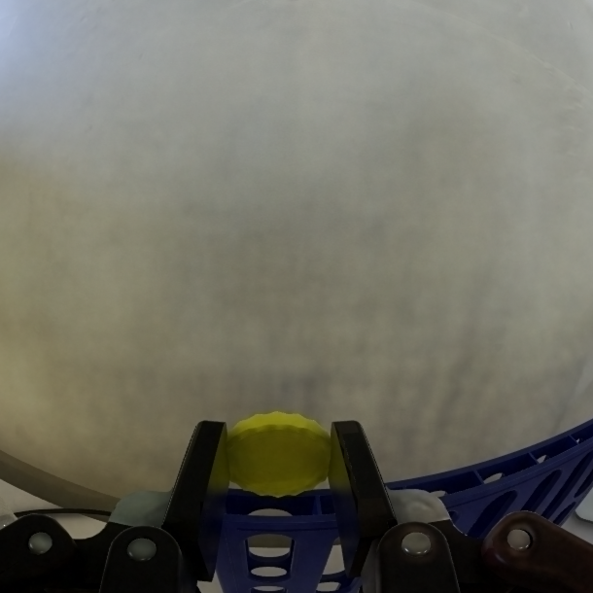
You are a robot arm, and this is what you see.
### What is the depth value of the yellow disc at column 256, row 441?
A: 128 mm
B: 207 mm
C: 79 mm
C

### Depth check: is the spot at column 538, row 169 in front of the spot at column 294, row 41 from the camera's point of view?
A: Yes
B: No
B

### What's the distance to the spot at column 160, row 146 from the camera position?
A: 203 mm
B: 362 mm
A

